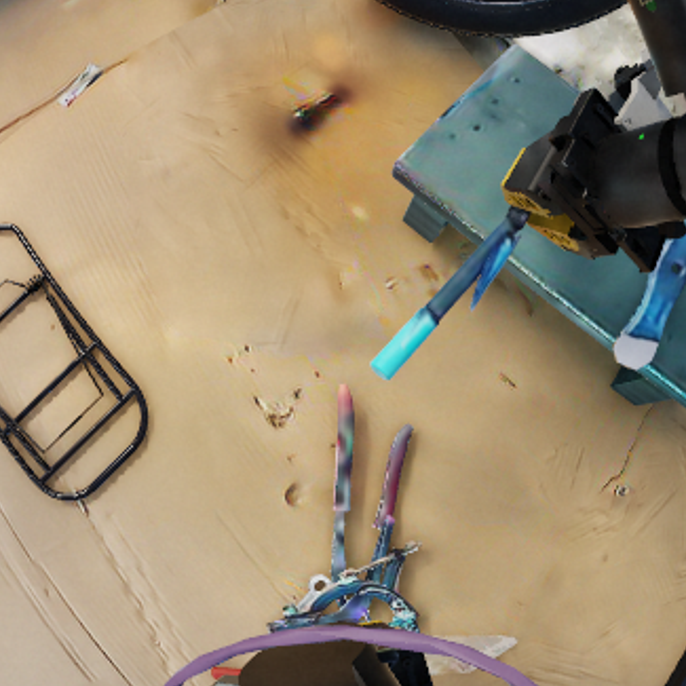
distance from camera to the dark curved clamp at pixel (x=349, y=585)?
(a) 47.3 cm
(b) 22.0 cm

a

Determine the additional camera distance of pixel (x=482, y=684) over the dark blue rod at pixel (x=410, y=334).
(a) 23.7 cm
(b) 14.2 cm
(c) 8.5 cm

b

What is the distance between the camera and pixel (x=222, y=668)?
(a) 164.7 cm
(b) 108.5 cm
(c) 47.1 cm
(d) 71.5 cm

c

